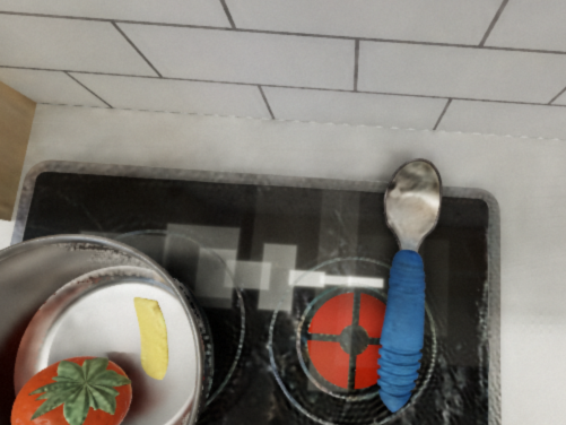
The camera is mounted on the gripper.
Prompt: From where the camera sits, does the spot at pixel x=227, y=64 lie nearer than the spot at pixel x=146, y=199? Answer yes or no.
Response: yes

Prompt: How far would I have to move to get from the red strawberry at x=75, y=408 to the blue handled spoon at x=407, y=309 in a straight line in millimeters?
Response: 148 mm

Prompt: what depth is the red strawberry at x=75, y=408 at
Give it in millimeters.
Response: 153 mm

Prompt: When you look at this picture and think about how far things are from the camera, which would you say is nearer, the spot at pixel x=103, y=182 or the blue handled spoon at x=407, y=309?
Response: the blue handled spoon at x=407, y=309

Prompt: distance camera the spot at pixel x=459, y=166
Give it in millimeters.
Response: 186 mm

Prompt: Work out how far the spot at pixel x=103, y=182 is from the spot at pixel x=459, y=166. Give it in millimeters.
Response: 209 mm

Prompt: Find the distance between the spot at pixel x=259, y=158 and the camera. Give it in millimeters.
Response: 212 mm

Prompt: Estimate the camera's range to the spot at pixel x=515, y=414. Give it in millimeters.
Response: 151 mm

